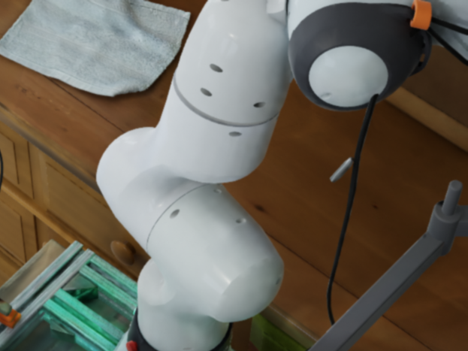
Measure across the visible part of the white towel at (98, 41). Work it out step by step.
True span ≈ 24.6 cm
Endpoints: (16, 21), (172, 60)
Apparent span = √((172 − 16)² + (60 − 21)²) = 161 px
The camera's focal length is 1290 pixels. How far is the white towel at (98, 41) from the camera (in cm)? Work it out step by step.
Distance from the camera = focal length × true span ÷ apparent span = 1290 × 24.6 ÷ 161 = 197.1 cm
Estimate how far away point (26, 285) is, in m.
1.80
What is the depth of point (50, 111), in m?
1.84
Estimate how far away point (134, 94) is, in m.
1.86
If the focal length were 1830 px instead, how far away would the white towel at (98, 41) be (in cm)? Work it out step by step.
Distance from the camera = focal length × true span ÷ apparent span = 1830 × 24.6 ÷ 161 = 279.6 cm
